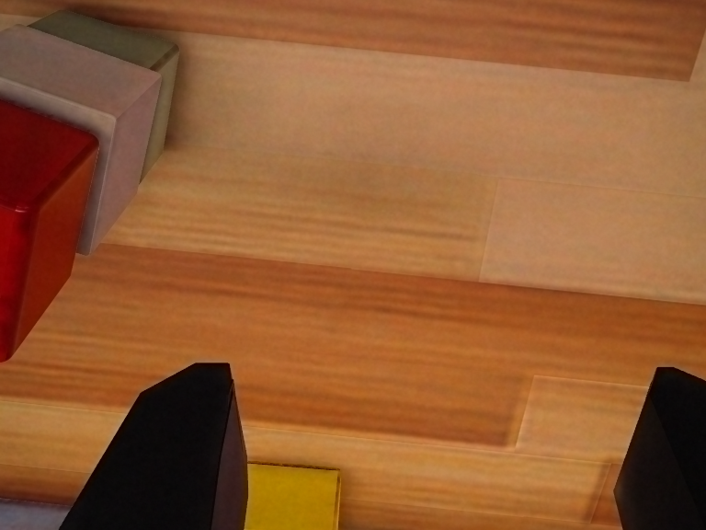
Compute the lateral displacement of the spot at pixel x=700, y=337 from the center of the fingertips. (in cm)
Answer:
Relative to the jaws, the side-to-side position of the spot at pixel x=700, y=337 is 8.7 cm right.
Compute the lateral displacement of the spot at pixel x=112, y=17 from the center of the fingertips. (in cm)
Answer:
Relative to the jaws, the side-to-side position of the spot at pixel x=112, y=17 is 6.8 cm left.
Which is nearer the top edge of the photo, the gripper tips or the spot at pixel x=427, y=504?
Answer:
The gripper tips are closer to the top edge than the spot at pixel x=427, y=504.
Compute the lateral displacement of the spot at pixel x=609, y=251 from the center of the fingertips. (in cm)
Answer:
Relative to the jaws, the side-to-side position of the spot at pixel x=609, y=251 is 5.7 cm right.
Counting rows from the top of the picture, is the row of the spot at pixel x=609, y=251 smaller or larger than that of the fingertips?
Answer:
The row number is smaller for the spot at pixel x=609, y=251.
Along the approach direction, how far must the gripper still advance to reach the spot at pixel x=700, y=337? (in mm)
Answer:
Along the tool axis, the spot at pixel x=700, y=337 sits beyond the tool tip by 85 mm.
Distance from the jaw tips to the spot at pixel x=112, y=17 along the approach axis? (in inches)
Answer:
Moving straight along its axis, the tool tip reaches the level of the spot at pixel x=112, y=17 after 4.2 in.
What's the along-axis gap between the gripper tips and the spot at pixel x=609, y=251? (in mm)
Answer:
The fingertips would draw level with the spot at pixel x=609, y=251 after a forward move of 90 mm.
